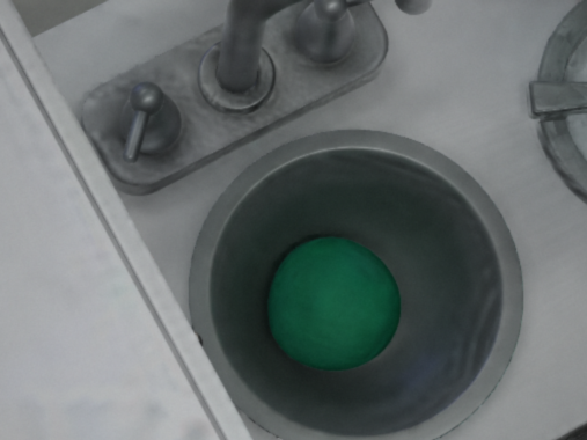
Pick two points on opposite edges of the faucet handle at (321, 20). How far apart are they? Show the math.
Real span ≈ 3.0 cm
Opposite edges: (303, 12), (355, 36)
Apparent span = sqrt((355 - 303)^2 + (36 - 12)^2) = 57 px
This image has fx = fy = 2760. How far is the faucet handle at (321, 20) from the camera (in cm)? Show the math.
Depth = focal length * real span / apparent span = 2760 * 3.0 / 57 = 145.3 cm
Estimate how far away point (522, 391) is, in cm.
136.0
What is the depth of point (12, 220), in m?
0.972
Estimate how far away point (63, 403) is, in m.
0.959
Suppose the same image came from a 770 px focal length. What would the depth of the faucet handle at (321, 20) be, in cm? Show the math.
Depth = focal length * real span / apparent span = 770 * 3.0 / 57 = 40.5 cm
